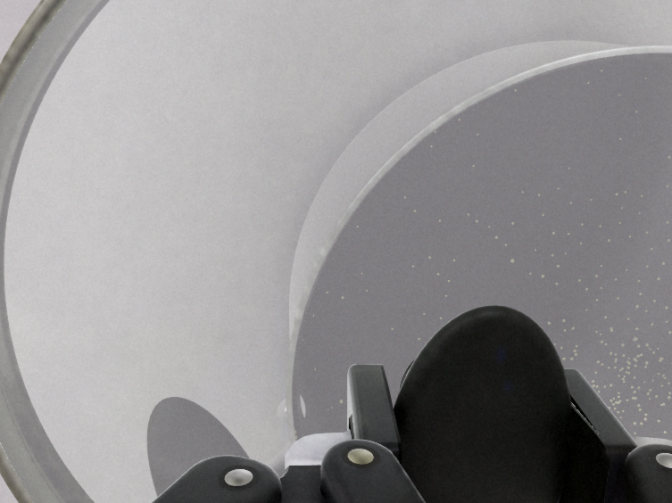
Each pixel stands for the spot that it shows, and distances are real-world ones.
* **line length the spot at pixel 499,451 to the spot at pixel 430,453:** 1.3cm.
* **the spot at pixel 499,451 z-depth:** 14.8cm.
* **depth of the spot at pixel 389,425:** 13.7cm.
* **point-to-point distance the spot at pixel 389,425–the spot at pixel 521,365:** 2.6cm.
* **the spot at pixel 430,453 z distance from camera:** 14.8cm.
* **farther one between the spot at pixel 521,365 and the spot at pixel 43,1:** The spot at pixel 43,1.
